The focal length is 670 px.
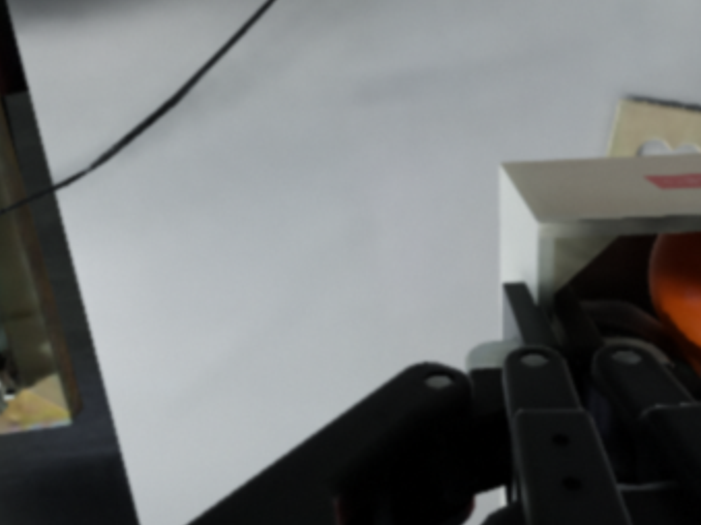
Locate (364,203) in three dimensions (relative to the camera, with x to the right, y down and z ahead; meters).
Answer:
(0.009, -0.033, 0.356)

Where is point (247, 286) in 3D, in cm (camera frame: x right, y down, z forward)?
(-5.5, 1.1, 37.6)

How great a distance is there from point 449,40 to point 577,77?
0.069 meters

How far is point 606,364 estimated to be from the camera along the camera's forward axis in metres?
0.120

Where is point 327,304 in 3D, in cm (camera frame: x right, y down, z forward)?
(-1.1, 2.2, 37.8)

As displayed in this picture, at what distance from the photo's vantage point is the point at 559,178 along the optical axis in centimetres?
17.6

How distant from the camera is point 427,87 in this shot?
33.2 centimetres

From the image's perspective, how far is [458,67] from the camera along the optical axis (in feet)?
1.075

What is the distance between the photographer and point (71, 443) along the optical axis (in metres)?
1.700

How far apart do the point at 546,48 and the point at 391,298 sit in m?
0.158

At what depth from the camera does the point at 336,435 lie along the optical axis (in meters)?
0.107

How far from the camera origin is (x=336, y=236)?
36.4 centimetres

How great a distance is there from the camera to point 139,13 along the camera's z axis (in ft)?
1.069

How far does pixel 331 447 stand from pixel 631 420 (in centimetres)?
4.8

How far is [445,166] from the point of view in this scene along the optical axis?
1.137ft
